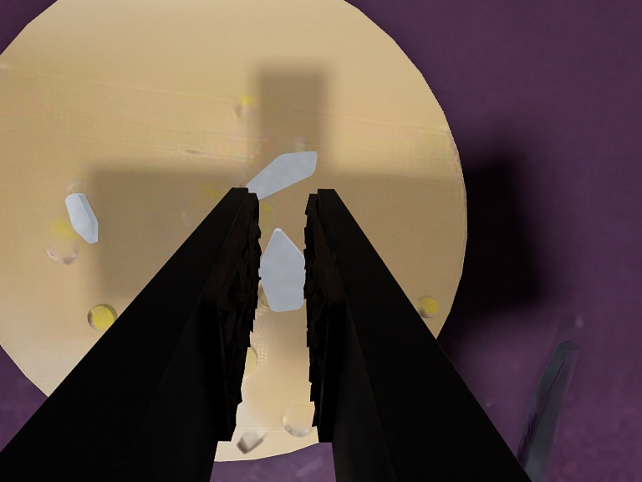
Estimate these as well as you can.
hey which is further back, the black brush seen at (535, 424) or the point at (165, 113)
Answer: It's the black brush seen at (535, 424).
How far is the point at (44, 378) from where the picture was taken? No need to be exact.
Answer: Close to 13cm.
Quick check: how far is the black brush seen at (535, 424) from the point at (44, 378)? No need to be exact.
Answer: Estimated: 22cm.
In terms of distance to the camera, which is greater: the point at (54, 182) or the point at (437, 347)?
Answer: The point at (54, 182), I'd say.
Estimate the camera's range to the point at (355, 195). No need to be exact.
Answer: It's roughly 13cm from the lens.
